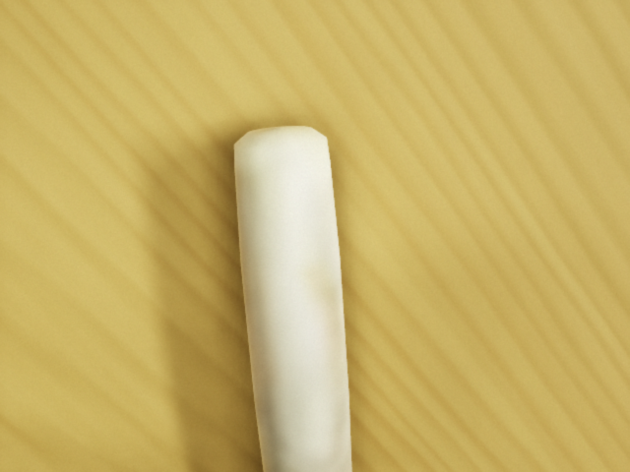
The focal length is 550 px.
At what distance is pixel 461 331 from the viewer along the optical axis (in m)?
0.099

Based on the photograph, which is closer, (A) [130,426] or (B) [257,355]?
(B) [257,355]

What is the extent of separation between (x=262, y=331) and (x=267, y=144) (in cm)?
2.8

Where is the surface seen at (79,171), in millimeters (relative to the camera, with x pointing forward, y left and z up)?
(91, 39, 11)

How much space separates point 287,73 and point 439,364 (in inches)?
2.28

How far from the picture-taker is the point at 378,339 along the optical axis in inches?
3.93

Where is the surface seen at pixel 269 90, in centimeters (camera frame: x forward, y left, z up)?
(8.7, 0.7, 2.3)

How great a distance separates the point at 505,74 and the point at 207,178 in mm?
50

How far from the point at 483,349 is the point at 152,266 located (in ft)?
0.200

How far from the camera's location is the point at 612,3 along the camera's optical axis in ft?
0.268

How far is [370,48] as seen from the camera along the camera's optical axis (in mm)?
84

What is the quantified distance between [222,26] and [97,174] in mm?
32

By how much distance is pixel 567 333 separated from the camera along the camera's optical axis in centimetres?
9.9

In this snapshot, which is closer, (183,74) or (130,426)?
(183,74)

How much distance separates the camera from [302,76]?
0.086 metres

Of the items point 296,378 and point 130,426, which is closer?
point 296,378

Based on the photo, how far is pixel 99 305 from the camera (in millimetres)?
99

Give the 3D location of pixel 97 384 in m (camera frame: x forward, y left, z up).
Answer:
(0.104, 0.041, -0.028)

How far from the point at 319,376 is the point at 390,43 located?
52 millimetres

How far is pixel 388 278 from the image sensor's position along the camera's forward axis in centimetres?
9.6

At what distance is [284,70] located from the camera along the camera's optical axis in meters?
0.086
